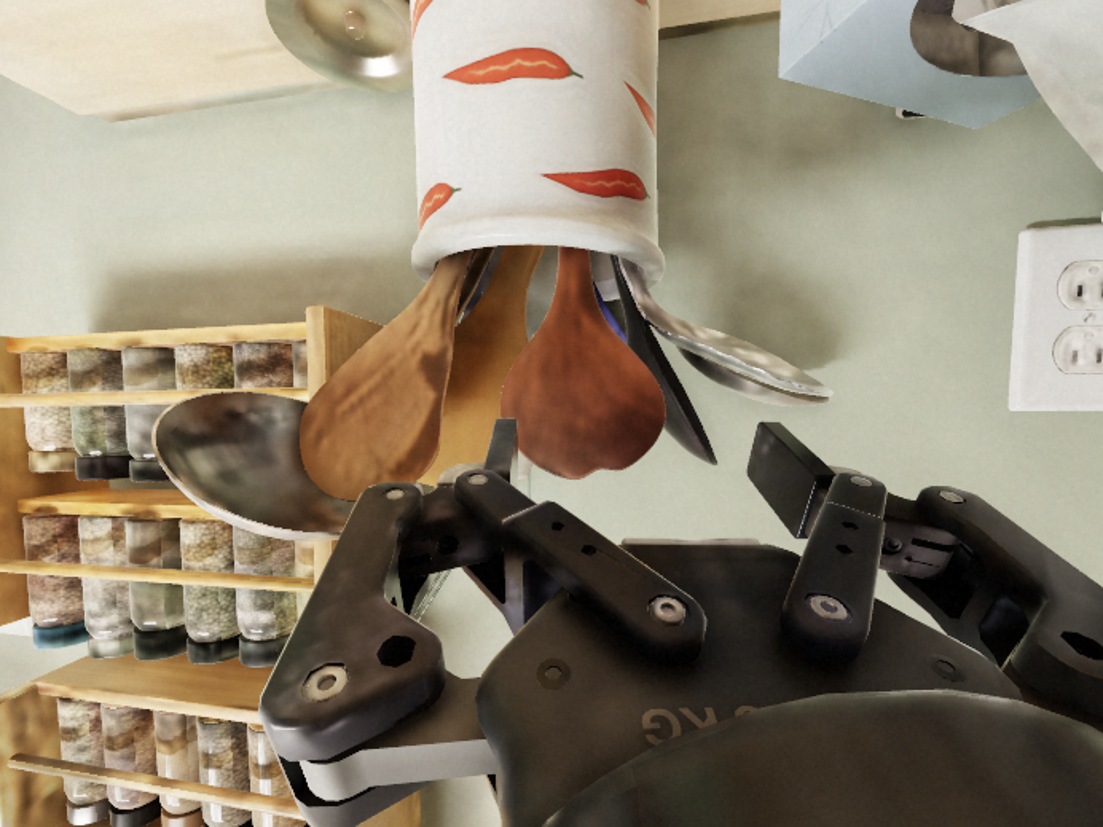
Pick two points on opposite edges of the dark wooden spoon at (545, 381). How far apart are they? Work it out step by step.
Actual size ≈ 6.0 cm
Endpoints: (500, 405), (623, 341)
Size in pixels = √((623 − 500)² + (405 − 341)²) = 139 px
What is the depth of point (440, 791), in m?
0.399
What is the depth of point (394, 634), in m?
0.072
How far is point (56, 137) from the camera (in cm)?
42.4
